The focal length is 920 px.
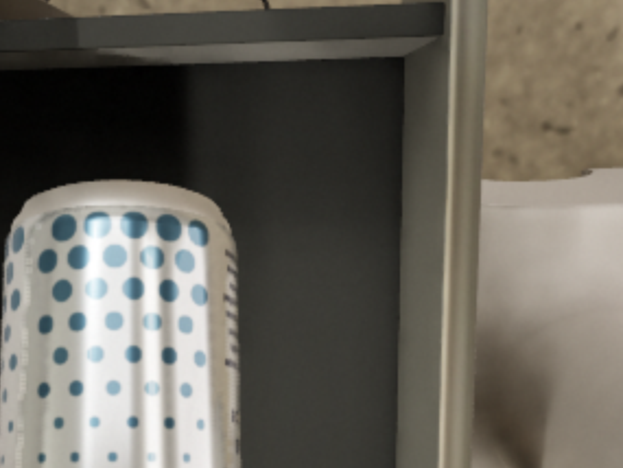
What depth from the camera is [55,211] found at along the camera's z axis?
0.18m

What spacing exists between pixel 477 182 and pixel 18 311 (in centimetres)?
23.1

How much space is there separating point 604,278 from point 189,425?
732mm

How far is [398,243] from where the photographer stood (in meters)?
0.51

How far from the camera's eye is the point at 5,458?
17.7 centimetres

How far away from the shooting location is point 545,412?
695mm

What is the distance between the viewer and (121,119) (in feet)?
1.61

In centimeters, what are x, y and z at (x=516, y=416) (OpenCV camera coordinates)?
(15.8, 14.3, 74.3)

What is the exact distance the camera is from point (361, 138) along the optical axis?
49.7 centimetres

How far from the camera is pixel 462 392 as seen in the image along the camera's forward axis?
385 mm

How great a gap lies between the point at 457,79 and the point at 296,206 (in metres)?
0.15

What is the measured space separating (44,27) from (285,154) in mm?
162

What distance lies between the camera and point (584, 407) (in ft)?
2.12

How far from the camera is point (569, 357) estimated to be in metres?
0.73

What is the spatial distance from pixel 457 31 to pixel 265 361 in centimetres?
22.0

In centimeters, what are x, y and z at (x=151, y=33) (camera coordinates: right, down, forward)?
(-6.5, -8.2, 37.4)

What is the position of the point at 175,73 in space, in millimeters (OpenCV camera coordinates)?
(-72, -86, 489)
